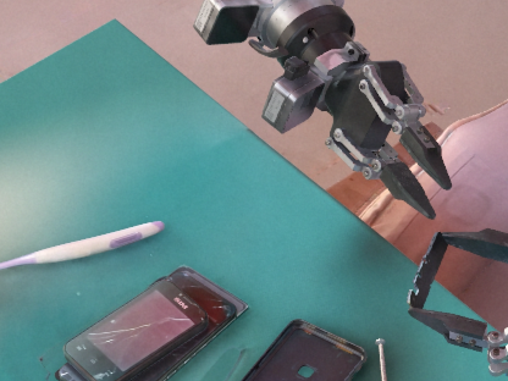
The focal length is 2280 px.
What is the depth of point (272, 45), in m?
1.89
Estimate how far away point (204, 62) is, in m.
3.35
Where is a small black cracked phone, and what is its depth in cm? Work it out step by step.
Position in the image: (178, 319)
Edge pixels: (79, 373), (191, 298)
Size in the image = √((191 - 79)² + (373 - 298)²) = 135 px
True size ≈ 11.8 cm
Depth = focal length · true size / size in the image = 2280 · 11.8 / 135 = 199.3 cm
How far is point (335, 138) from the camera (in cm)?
184.2
